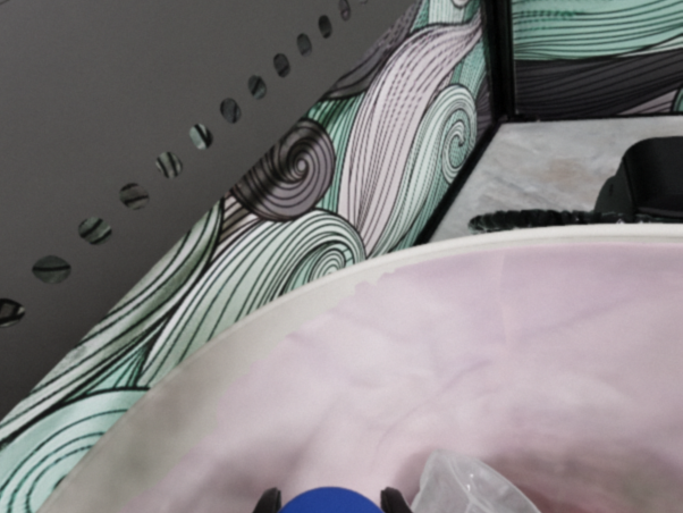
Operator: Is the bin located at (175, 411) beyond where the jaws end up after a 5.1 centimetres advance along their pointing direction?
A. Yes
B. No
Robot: B
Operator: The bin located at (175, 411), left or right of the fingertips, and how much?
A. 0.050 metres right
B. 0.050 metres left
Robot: B
